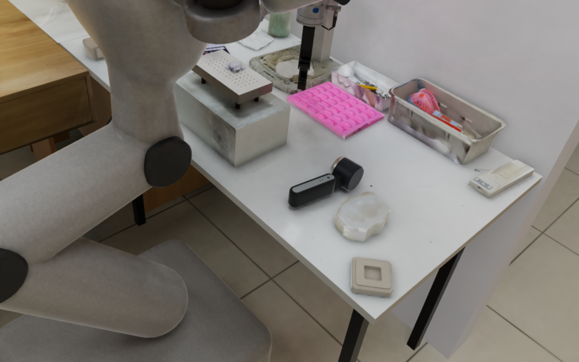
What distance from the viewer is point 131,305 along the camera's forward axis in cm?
112.1

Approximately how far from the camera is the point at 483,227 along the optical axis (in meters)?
1.041

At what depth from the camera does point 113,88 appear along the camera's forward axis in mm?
896

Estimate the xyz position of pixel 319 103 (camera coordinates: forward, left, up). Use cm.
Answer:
(130.8, -7.5, 19.2)

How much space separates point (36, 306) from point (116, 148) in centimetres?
31.5

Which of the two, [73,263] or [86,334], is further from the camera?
[86,334]

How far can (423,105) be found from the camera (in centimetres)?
126.5

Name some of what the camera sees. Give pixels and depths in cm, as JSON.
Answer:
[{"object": "silver rectangular container", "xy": [474, 119], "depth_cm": 124.7}, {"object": "cream scalloped block", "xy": [365, 216], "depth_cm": 98.0}, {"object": "white remote control", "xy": [512, 170], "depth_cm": 116.3}, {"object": "black handheld fan", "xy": [308, 191], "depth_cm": 100.4}, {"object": "pink mold", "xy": [355, 113], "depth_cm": 128.9}]

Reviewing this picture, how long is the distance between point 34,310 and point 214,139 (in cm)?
47.0

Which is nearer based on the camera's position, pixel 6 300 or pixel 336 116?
pixel 6 300

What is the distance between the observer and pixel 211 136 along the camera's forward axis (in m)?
1.123

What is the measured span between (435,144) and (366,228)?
36.3 centimetres

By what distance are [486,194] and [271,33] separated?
0.812 meters

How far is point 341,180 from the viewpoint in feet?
3.459

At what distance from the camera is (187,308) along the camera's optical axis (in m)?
1.405

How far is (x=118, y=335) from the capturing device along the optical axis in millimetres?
1324

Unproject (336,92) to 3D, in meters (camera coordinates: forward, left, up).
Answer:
(1.353, -0.121, 0.226)
